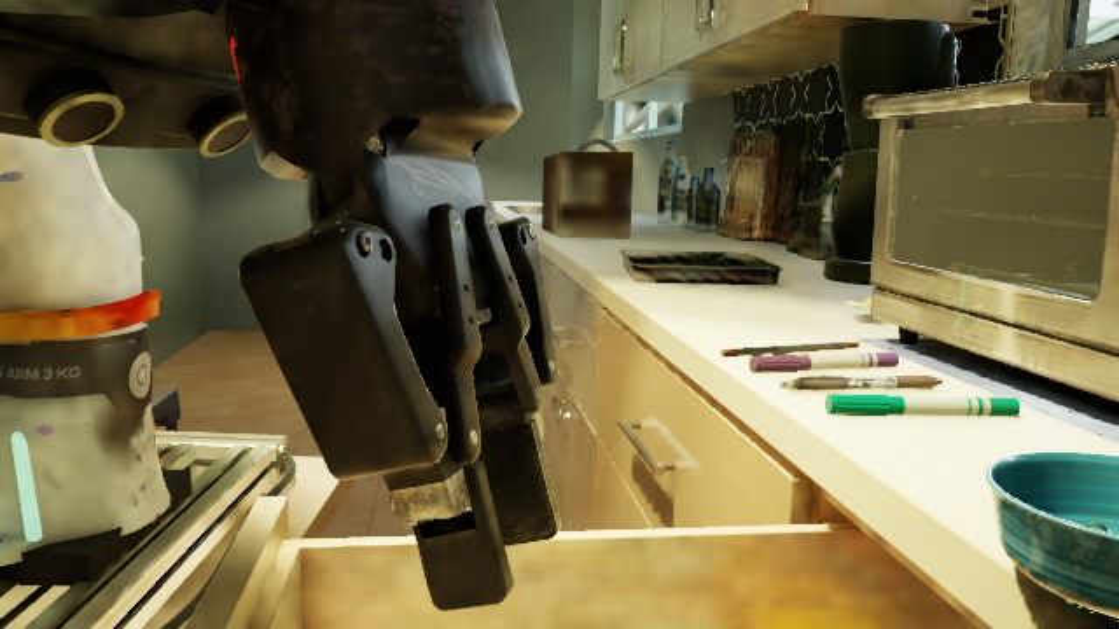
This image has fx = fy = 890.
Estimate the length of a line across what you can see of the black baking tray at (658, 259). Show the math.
Physical span ≈ 26.8 cm
Edge pixels: (624, 265), (782, 269)
Span in pixels = √((782 - 624)² + (269 - 265)²) = 158 px
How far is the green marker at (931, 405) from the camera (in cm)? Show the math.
Physical span ≈ 14.3 cm
Edge pixels: (825, 404), (1019, 407)
Span in pixels = √((1019 - 825)² + (407 - 404)²) = 194 px
Depth = focal length × physical span / span in pixels = 890 × 14.3 / 194 = 65.6 cm
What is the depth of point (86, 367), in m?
0.62
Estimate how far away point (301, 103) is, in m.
0.22
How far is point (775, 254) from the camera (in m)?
2.01
